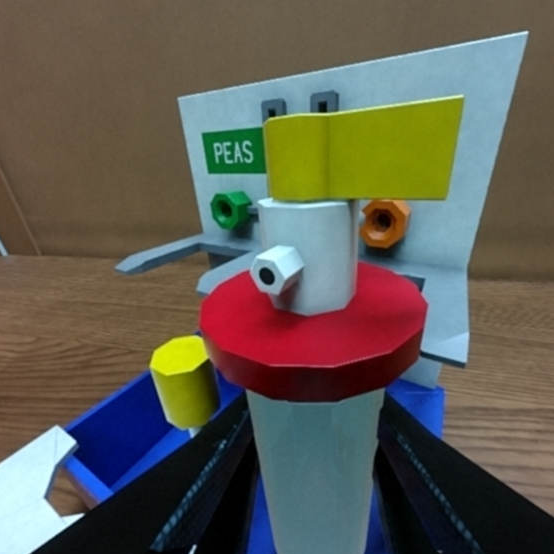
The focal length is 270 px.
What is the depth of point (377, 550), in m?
0.132
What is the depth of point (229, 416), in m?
0.072
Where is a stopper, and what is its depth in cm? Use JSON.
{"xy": [272, 328], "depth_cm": 5.2}
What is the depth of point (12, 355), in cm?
28.5
